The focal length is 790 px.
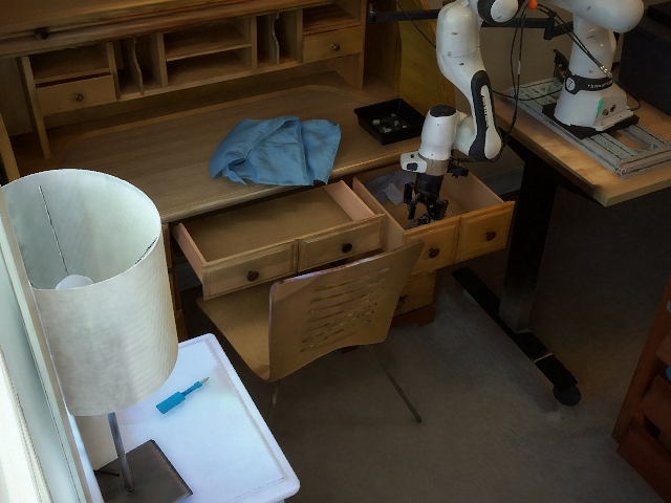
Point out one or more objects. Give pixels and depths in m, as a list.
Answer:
- blue cloth [288, 153]: 2.199 m
- wooden chair [301, 318]: 1.863 m
- black tray [403, 111]: 2.437 m

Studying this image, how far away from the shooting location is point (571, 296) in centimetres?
296.0

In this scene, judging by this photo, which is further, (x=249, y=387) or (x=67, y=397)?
(x=249, y=387)

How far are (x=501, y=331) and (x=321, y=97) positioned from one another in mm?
1037

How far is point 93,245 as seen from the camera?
1.271 metres

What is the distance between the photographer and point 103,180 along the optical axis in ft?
3.890

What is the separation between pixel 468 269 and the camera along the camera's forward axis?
9.413 feet

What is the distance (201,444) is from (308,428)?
945 mm

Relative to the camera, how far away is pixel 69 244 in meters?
1.265

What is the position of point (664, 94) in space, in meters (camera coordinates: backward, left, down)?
(-2.326, -0.968, -0.461)

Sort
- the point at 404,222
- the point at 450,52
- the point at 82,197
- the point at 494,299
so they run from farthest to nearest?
the point at 494,299, the point at 404,222, the point at 450,52, the point at 82,197

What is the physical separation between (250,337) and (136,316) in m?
1.140

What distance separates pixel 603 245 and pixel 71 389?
8.516ft

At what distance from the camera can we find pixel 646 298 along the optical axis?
2959 mm

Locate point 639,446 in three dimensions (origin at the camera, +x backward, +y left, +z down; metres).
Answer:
(-2.301, -0.884, 0.569)

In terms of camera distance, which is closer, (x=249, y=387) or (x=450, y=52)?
(x=450, y=52)

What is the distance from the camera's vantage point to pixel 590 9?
194.4 centimetres

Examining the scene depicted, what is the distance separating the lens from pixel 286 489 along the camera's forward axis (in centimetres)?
145.9
